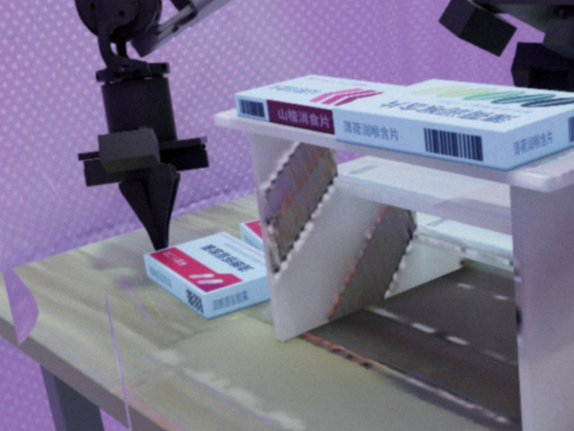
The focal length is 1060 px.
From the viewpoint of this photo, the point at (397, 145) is 563mm away.
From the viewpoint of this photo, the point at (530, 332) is 536mm away.
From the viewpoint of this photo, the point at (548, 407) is 555mm away.
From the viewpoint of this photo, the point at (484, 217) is 632mm away.
